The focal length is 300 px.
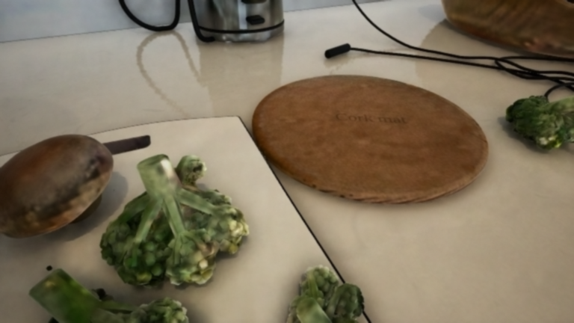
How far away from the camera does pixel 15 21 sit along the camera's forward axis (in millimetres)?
409

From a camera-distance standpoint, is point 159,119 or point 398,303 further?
point 159,119

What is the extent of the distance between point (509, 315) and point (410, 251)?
46 millimetres

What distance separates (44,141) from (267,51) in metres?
0.304

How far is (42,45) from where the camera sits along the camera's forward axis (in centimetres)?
40.7

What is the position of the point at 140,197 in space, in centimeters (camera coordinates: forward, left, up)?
(13.6, 6.7, -1.6)

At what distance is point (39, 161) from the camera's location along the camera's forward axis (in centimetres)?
13.0

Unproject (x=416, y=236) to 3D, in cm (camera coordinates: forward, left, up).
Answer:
(16.2, -7.0, -4.1)

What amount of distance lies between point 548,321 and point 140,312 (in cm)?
16.4

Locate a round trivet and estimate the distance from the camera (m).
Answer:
(375, 163), 0.199 m

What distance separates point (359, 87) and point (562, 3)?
0.264 meters

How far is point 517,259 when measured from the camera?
0.151 metres

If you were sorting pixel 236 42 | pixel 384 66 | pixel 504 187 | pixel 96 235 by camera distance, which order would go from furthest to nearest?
pixel 236 42, pixel 384 66, pixel 504 187, pixel 96 235

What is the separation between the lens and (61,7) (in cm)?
42.4

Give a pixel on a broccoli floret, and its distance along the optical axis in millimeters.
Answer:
[542, 120], 220 millimeters

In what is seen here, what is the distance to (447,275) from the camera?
0.471 feet

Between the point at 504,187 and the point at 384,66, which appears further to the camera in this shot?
the point at 384,66

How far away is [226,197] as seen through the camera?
0.147 metres

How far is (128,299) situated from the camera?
0.403ft
